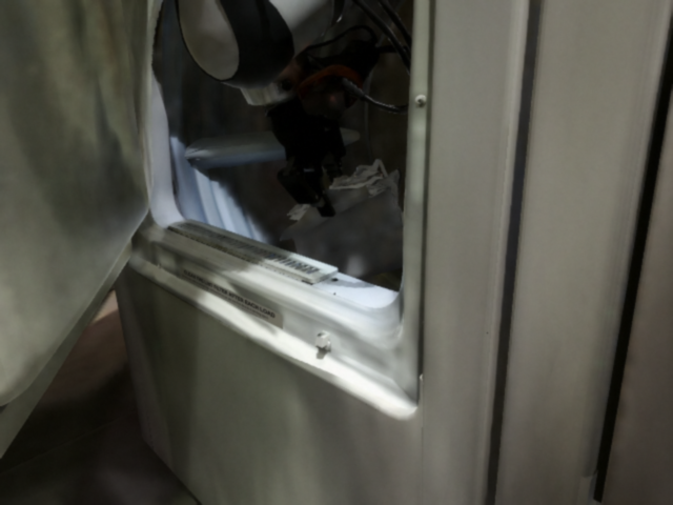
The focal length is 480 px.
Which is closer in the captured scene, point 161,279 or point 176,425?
point 161,279

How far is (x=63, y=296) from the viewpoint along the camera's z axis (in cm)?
32.0

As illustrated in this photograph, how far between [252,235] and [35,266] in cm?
60.8

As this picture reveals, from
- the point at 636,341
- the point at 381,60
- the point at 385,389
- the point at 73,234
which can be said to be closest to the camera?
the point at 636,341

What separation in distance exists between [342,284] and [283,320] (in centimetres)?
7.2

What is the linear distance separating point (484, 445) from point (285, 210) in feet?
2.29

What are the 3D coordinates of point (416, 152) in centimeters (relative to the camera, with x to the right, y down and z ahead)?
(5.3, -6.6, 31.5)

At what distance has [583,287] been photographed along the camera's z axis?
23.4cm

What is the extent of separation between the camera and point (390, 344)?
387mm

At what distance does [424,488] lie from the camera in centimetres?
37.0

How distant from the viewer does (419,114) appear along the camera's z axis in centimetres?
30.7

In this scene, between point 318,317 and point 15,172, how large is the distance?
0.867 feet

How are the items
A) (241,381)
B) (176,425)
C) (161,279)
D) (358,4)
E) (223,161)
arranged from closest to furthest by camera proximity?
(358,4), (241,381), (161,279), (176,425), (223,161)

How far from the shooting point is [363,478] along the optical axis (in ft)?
1.39

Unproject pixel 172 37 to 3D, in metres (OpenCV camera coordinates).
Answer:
(-0.249, -0.327, 0.728)

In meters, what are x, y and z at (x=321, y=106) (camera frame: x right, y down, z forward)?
(-0.016, -0.149, 0.489)

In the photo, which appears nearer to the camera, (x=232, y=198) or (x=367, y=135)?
(x=232, y=198)

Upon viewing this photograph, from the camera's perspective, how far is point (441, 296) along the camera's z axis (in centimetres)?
30.9

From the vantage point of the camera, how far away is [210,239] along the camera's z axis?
0.61 metres

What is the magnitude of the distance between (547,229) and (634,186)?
43 millimetres

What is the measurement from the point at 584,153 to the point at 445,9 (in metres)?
0.11

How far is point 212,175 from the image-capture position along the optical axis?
2.823 ft
